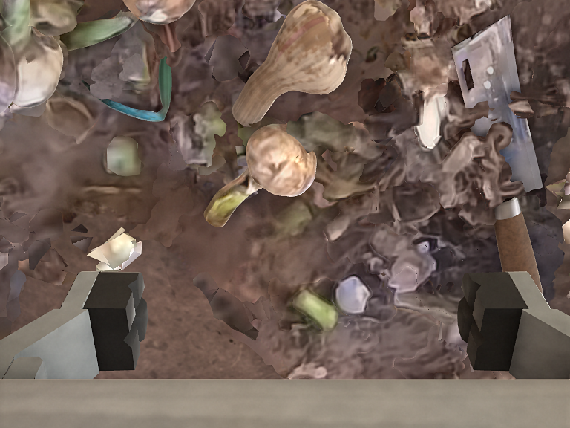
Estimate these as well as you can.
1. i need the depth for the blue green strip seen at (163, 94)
43.9 centimeters.
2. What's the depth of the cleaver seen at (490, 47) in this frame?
39.7 centimeters.
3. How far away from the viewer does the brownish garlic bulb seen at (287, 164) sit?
41.3 centimeters.
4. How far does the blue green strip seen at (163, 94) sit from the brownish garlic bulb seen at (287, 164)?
10.2 centimeters.
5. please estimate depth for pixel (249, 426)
9.7 centimeters.
